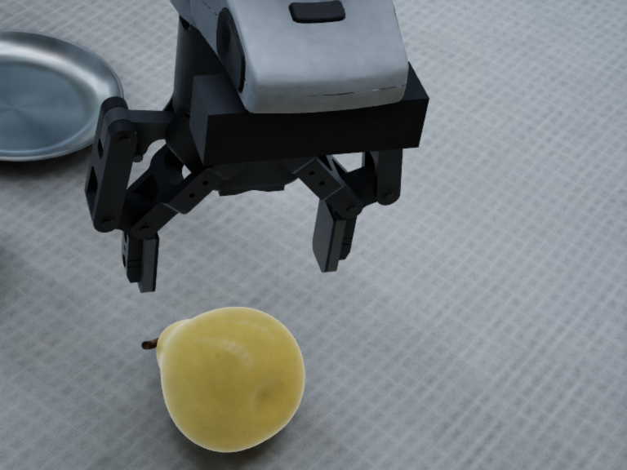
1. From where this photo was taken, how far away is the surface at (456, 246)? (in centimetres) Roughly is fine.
Roughly 93 cm
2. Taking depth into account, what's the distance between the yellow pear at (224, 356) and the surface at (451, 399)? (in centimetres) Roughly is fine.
Roughly 16 cm
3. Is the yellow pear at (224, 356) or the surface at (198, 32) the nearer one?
The surface at (198, 32)
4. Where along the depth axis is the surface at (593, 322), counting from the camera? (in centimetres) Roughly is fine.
Roughly 89 cm
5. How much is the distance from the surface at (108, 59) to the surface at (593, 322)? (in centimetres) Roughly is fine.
Roughly 38 cm
